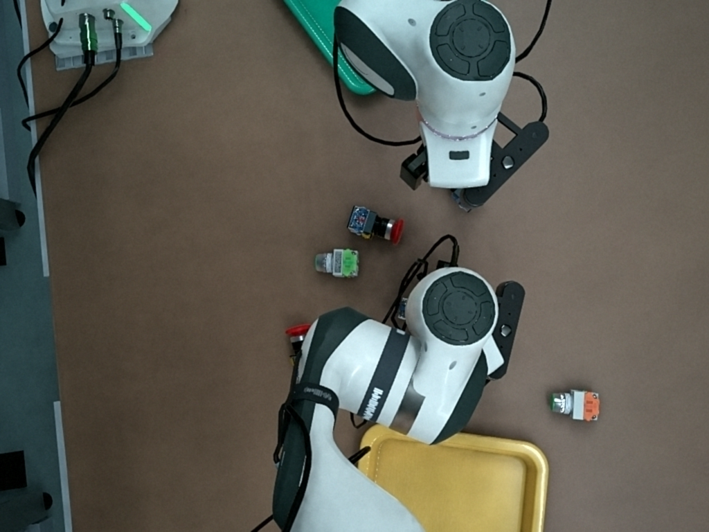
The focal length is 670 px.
<question>Camera distance of the green button at (343,265)? Report lengths in millimetres.</question>
<answer>approximately 976 mm</answer>
<question>Can you tell me whether pixel (374,86) or pixel (92,171) is closer to the camera?</question>
<answer>pixel (374,86)</answer>
<question>Which of pixel (240,36) and pixel (57,488) is the camera farther from?</question>
<answer>pixel (57,488)</answer>
<question>Distance from camera: which is greater, pixel (701,75) or pixel (464,272)?</question>
<answer>pixel (701,75)</answer>
<question>depth of pixel (617,385)
Report lengths in millimetres.</question>
<answer>approximately 959 mm</answer>
<question>Distance from the green button at (343,265) to pixel (374,86)? Report lengths in millimetres.</question>
<answer>approximately 364 mm</answer>
<question>Pixel (92,171) from pixel (617,385), distance? Report lengths in millimetres.</question>
<answer>approximately 859 mm</answer>
